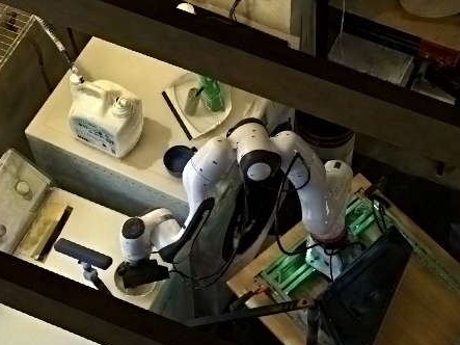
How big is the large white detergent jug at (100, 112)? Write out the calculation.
Physical span: about 25.2 cm
Edge pixels: (72, 99), (141, 132)
Apparent span = sqrt((141 - 72)^2 + (132 - 99)^2) = 76 px
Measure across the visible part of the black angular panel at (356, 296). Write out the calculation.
Physical span: about 20.6 cm
Edge pixels: (328, 285), (388, 310)
Apparent span = sqrt((388 - 328)^2 + (310 - 285)^2) = 65 px
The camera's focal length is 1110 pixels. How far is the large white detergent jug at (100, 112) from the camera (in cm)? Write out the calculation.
Distance from the camera = focal length * physical span / apparent span = 1110 * 25.2 / 76 = 368.1 cm
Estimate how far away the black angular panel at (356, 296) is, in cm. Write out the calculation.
Distance from the camera = focal length * physical span / apparent span = 1110 * 20.6 / 65 = 351.8 cm
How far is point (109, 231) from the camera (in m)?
3.692
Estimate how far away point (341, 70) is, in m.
2.155
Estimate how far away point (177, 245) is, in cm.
329.5
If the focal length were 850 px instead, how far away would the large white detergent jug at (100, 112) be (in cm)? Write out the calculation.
Distance from the camera = focal length * physical span / apparent span = 850 * 25.2 / 76 = 281.8 cm
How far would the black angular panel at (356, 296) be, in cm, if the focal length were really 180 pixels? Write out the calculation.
Distance from the camera = focal length * physical span / apparent span = 180 * 20.6 / 65 = 57.0 cm
